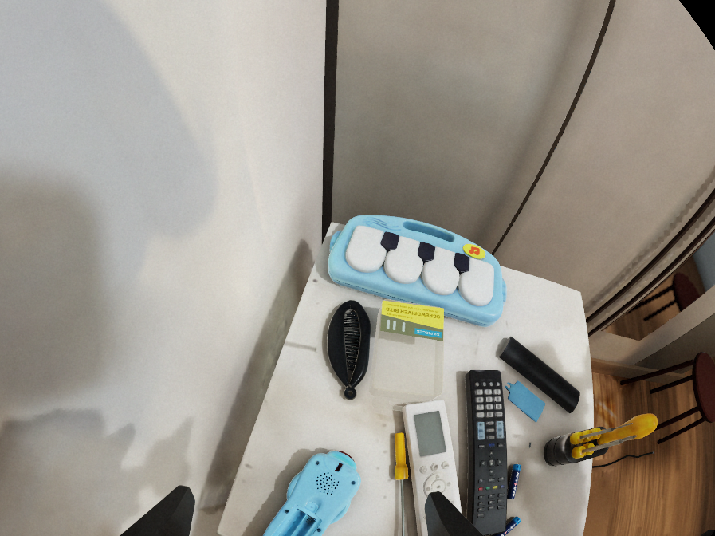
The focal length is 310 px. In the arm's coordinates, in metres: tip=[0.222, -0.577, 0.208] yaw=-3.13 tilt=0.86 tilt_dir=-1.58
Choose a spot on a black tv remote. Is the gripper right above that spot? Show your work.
Black tv remote: pixel (481, 506)
Spot straight below the gripper: (316, 480)
Error right in the image ≈ 0.188 m
Error up in the image ≈ -0.051 m
Image right, in the arm's axes = (cos(yaw), sin(yaw)) = (cos(-3.13), sin(-3.13)) = (-1.000, -0.012)
Image up, in the arm's axes = (-sin(yaw), cos(yaw)) = (0.012, -1.000)
Move = error right * image right + error up * image up = 0.188 * (-1.000, -0.012) + (-0.051) * (0.012, -1.000) = (-0.189, 0.049) m
Goal = tip + move = (0.222, -0.577) + (-0.189, 0.049) = (0.033, -0.528) m
Distance to move = sqrt((-0.189)^2 + 0.049^2) = 0.195 m
Lined up (within 0.02 m)? 0.195 >= 0.02, so no
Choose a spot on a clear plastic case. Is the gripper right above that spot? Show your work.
Clear plastic case: pixel (407, 351)
Spot straight below the gripper: (316, 480)
Error right in the image ≈ 0.106 m
Error up in the image ≈ 0.144 m
Image right, in the arm's axes = (cos(yaw), sin(yaw)) = (cos(-3.13), sin(-3.13)) = (-1.000, -0.012)
Image up, in the arm's axes = (-sin(yaw), cos(yaw)) = (0.012, -1.000)
Move = error right * image right + error up * image up = 0.106 * (-1.000, -0.012) + 0.144 * (0.012, -1.000) = (-0.104, -0.145) m
Goal = tip + move = (0.222, -0.577) + (-0.104, -0.145) = (0.118, -0.722) m
Distance to move = sqrt((-0.104)^2 + (-0.145)^2) = 0.178 m
Lined up (within 0.02 m)? 0.178 >= 0.02, so no
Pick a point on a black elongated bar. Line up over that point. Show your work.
Black elongated bar: pixel (532, 363)
Spot straight below the gripper: (316, 480)
Error right in the image ≈ 0.300 m
Error up in the image ≈ 0.125 m
Image right, in the arm's axes = (cos(yaw), sin(yaw)) = (cos(-3.13), sin(-3.13)) = (-1.000, -0.012)
Image up, in the arm's axes = (-sin(yaw), cos(yaw)) = (0.012, -1.000)
Move = error right * image right + error up * image up = 0.300 * (-1.000, -0.012) + 0.125 * (0.012, -1.000) = (-0.298, -0.129) m
Goal = tip + move = (0.222, -0.577) + (-0.298, -0.129) = (-0.076, -0.706) m
Distance to move = sqrt((-0.298)^2 + (-0.129)^2) = 0.325 m
Lined up before the move (within 0.02 m)? 0.325 >= 0.02, so no
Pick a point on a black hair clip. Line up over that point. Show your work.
Black hair clip: pixel (335, 325)
Spot straight below the gripper: (316, 480)
Error right in the image ≈ 0.023 m
Error up in the image ≈ 0.190 m
Image right, in the arm's axes = (cos(yaw), sin(yaw)) = (cos(-3.13), sin(-3.13)) = (-1.000, -0.012)
Image up, in the arm's axes = (-sin(yaw), cos(yaw)) = (0.012, -1.000)
Move = error right * image right + error up * image up = 0.023 * (-1.000, -0.012) + 0.190 * (0.012, -1.000) = (-0.021, -0.190) m
Goal = tip + move = (0.222, -0.577) + (-0.021, -0.190) = (0.201, -0.767) m
Distance to move = sqrt((-0.021)^2 + (-0.190)^2) = 0.191 m
Lined up before the move (within 0.02 m)? 0.191 >= 0.02, so no
